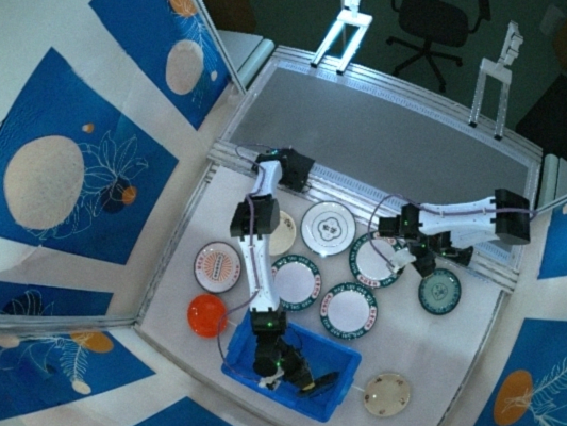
Question: How far off is the beige plate at <384, 388> from whoever took this picture, in inches? A rough figure will do.
Answer: Approximately 31 inches

Question: Verify: point <392, 399> has smaller depth from the camera than the orange plate at <207, 317>. True or false?
Answer: True

Question: What's the camera's distance to point <215, 200>, in inches? A rough figure will do.
Answer: Approximately 42 inches

